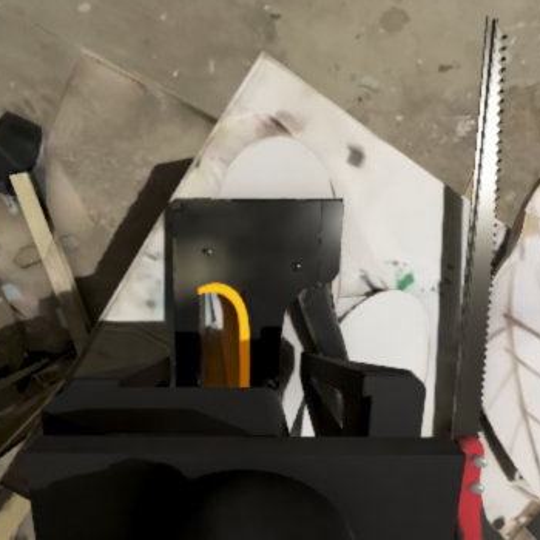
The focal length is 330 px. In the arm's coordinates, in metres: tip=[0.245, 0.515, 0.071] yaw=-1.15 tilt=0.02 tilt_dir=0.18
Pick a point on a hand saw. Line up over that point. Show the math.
Hand saw: pixel (472, 372)
Going straight down, the gripper lands at: (234, 356)
Error right in the picture: about 0.137 m
Error up in the picture: about -0.008 m
Picture right, in the arm's axes = (cos(yaw), sin(yaw)) = (cos(-1.15), sin(-1.15)) = (0.408, -0.913)
Picture up, in the arm's axes = (-sin(yaw), cos(yaw)) = (0.913, 0.408)
Move = error right * picture right + error up * picture up = 0.137 * (0.408, -0.913) + (-0.008) * (0.913, 0.408) = (0.049, -0.128) m
Target = tip + move = (0.245, 0.515) + (0.049, -0.128) = (0.294, 0.387) m
Distance to move = sqrt(0.049^2 + (-0.128)^2) = 0.137 m
Lined up before moving (within 0.02 m)? 0.137 >= 0.02, so no
